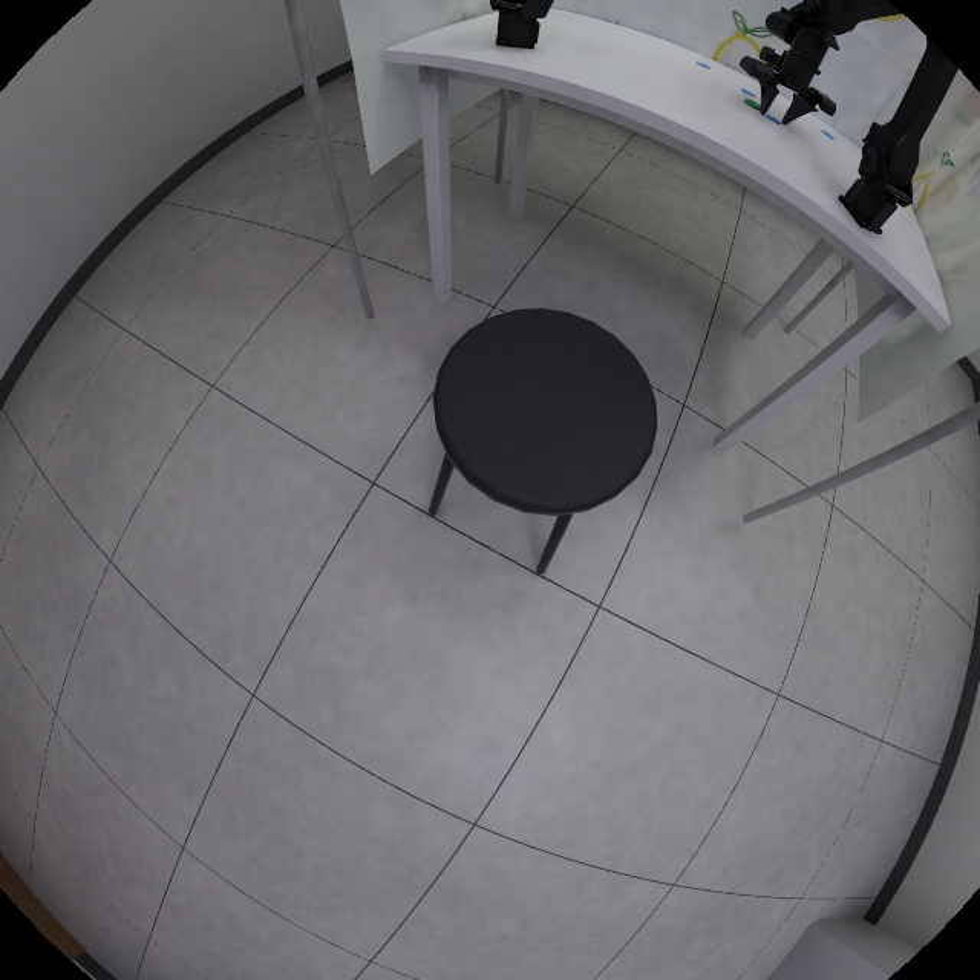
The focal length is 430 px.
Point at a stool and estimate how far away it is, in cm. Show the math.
Location: (535, 392)
Opposite edges: (436, 376), (630, 483)
Size in pixels = √((630 − 436)² + (483 − 376)²) = 222 px
True size ≈ 29.5 cm
Depth = focal length × true size / size in pixels = 430 × 29.5 / 222 = 57.1 cm
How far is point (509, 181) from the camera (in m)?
1.342
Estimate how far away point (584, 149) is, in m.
1.452
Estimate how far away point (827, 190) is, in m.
0.396
